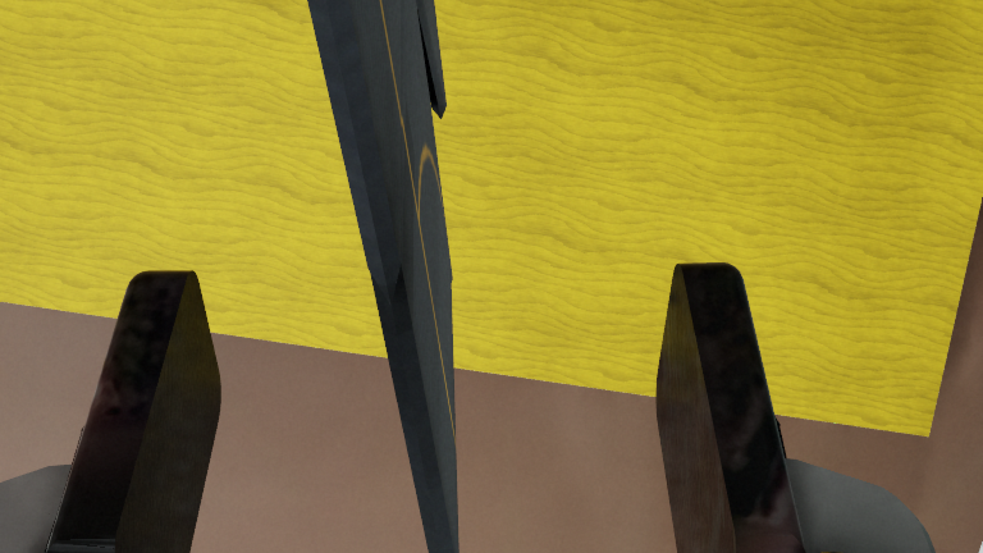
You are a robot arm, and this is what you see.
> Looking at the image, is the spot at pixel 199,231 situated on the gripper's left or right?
left
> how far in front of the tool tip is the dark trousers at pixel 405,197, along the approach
1.1 in
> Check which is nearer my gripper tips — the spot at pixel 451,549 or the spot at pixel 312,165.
the spot at pixel 451,549
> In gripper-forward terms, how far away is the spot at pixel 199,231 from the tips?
12.7 in
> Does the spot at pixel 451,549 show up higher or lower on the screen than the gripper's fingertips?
lower
